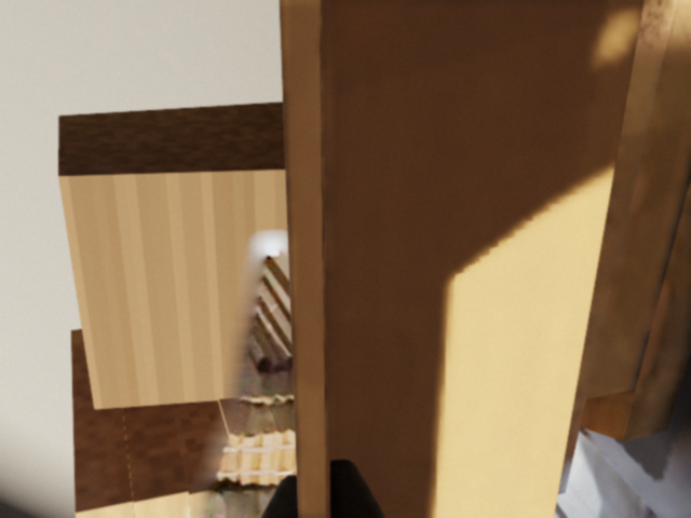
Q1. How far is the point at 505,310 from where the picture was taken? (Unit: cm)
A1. 12.5 cm

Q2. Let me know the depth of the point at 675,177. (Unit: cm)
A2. 28.0 cm

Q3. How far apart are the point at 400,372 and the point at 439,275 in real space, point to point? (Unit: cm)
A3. 2.0 cm

